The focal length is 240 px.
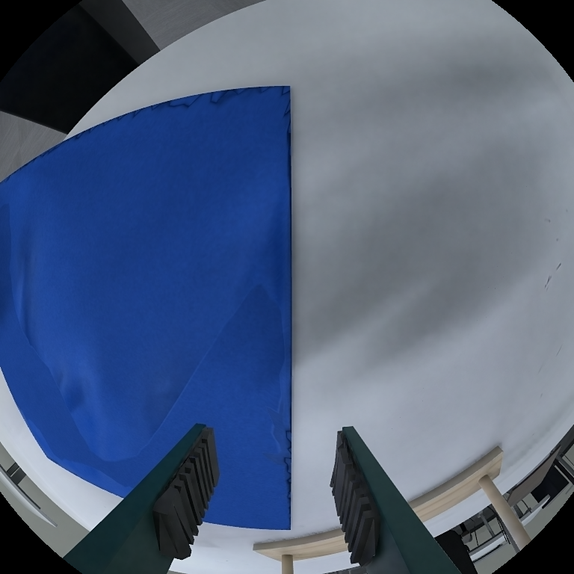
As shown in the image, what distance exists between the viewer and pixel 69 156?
10.6 centimetres

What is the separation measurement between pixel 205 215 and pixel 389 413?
17.2 cm

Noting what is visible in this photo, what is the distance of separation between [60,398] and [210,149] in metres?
0.262

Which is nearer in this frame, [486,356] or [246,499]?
[486,356]

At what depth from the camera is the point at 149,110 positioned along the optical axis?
0.104m

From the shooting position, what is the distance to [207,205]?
0.379ft

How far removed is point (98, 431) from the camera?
0.152m

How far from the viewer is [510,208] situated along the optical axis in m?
0.115

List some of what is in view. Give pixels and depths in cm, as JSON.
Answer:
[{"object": "light wooden rack", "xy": [486, 468], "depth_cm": 15.3}]

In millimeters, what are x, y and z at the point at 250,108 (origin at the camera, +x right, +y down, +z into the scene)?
(-19, -96, 105)

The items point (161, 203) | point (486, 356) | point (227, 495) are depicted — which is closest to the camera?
point (161, 203)

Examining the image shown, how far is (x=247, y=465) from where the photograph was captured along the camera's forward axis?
0.151 metres

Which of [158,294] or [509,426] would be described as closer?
[158,294]

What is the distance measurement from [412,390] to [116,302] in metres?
0.202

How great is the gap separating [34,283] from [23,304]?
0.038 metres

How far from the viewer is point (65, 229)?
117 millimetres

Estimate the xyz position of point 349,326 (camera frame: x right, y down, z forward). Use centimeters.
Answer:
(3.5, 2.2, 13.1)

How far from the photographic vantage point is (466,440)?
6.12 inches
